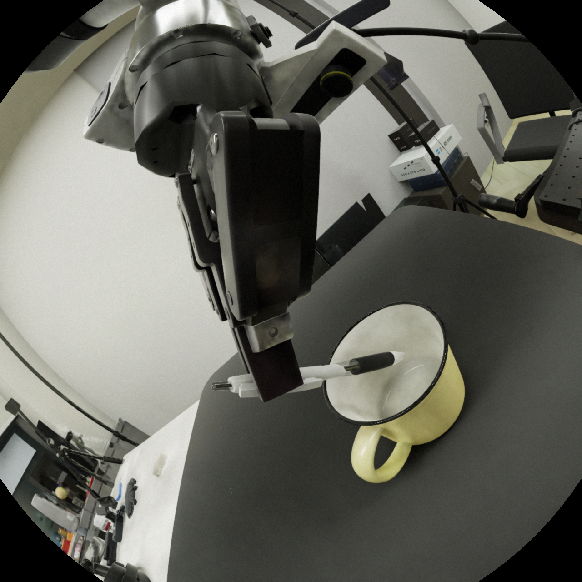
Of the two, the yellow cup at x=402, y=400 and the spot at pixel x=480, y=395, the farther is the yellow cup at x=402, y=400.
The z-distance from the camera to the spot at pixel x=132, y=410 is 130.2 cm.
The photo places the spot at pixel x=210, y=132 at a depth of 6.4 cm.
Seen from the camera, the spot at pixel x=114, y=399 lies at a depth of 125.3 cm.
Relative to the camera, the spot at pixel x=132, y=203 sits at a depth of 101.8 cm.
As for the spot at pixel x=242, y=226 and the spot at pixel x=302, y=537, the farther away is the spot at pixel x=302, y=537.
